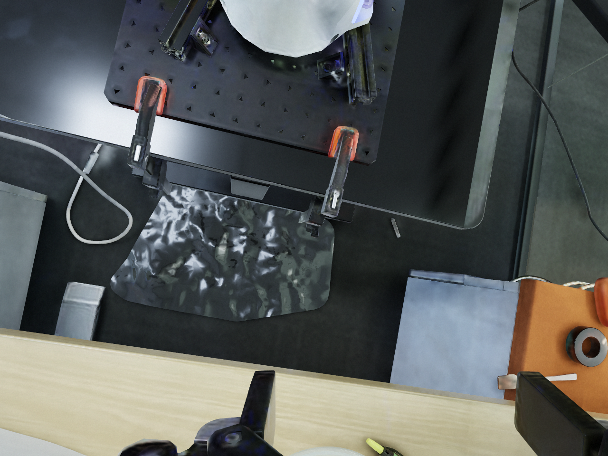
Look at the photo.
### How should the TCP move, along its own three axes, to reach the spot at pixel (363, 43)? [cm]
Shift 3 centimeters right, 22 centimeters up and 34 centimeters forward.

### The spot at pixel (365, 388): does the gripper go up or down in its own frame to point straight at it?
You'd move down.

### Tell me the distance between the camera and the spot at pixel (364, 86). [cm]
47 centimeters, roughly.

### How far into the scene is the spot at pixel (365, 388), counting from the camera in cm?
Approximately 51 centimeters.

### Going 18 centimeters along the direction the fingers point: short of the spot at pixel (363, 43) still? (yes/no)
yes

